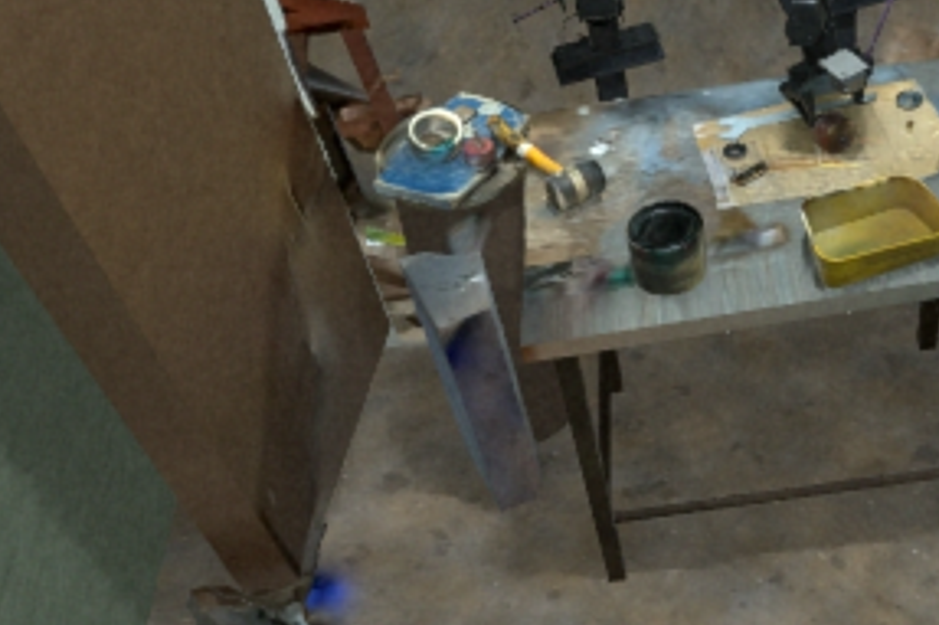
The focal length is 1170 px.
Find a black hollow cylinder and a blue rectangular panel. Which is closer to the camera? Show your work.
Black hollow cylinder: pixel (655, 230), depth ≈ 185.9 cm
Blue rectangular panel: pixel (453, 191), depth ≈ 212.4 cm
Comparison: 185.9 < 212.4
Closer: black hollow cylinder
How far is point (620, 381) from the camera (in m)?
2.707
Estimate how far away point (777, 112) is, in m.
2.066
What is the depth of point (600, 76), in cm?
229.2
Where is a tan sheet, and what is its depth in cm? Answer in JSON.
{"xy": [871, 142], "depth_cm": 197.9}
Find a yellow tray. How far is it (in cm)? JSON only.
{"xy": [881, 233], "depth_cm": 183.3}
